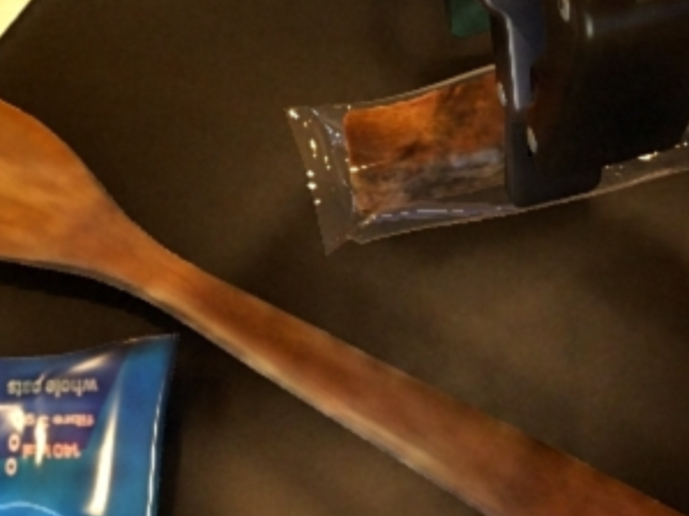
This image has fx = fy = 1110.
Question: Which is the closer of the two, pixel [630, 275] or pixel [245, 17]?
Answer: Pixel [630, 275]

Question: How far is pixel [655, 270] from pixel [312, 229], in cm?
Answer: Roughly 8.8 centimetres

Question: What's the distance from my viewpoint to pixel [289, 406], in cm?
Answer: Roughly 26.6 centimetres

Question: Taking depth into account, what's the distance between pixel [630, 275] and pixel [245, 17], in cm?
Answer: Roughly 13.9 centimetres

